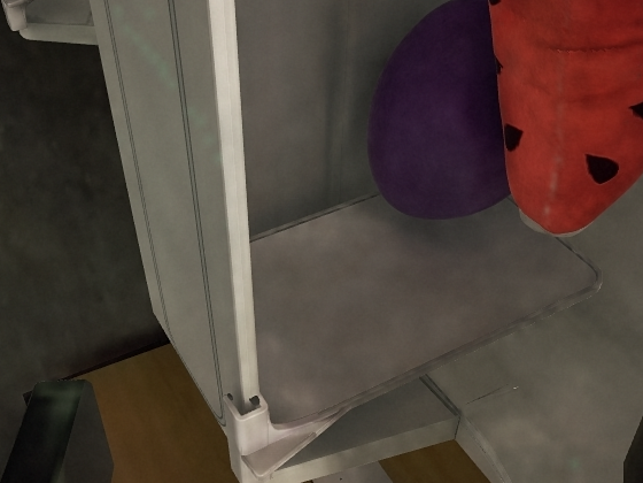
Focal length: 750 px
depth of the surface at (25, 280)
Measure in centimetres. 137.1
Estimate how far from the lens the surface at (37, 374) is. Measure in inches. 60.6
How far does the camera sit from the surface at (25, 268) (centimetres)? 135.5
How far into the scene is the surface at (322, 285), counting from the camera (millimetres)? 263
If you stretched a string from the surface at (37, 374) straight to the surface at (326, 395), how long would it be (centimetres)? 145.1
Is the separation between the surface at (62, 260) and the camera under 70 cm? nope
